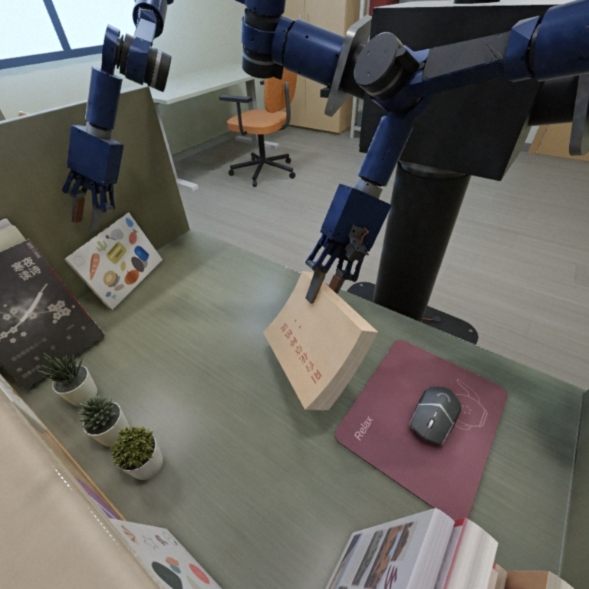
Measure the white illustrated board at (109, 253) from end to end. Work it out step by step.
Real size ≈ 15.0 cm
Edges: (96, 235), (134, 286)
Apparent size = √((134 − 96)² + (286 − 235)²) = 64 px
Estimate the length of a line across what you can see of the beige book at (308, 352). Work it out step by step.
Real size ≈ 15.5 cm
Edges: (289, 382), (342, 300)
Apparent size = √((342 − 289)² + (382 − 300)²) = 98 px
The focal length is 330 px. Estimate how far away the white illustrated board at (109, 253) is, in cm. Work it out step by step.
Distance from the camera = focal length × real size ÷ apparent size = 330 × 15.0 ÷ 64 = 77.3 cm
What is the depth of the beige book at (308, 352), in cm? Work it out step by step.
Distance from the camera = focal length × real size ÷ apparent size = 330 × 15.5 ÷ 98 = 52.2 cm
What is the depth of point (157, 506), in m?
0.484
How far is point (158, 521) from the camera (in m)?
0.471
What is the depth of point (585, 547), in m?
0.389
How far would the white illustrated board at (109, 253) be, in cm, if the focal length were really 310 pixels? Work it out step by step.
Distance from the camera = focal length × real size ÷ apparent size = 310 × 15.0 ÷ 64 = 72.7 cm
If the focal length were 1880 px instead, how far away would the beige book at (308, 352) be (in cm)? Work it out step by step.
Distance from the camera = focal length × real size ÷ apparent size = 1880 × 15.5 ÷ 98 = 297.3 cm
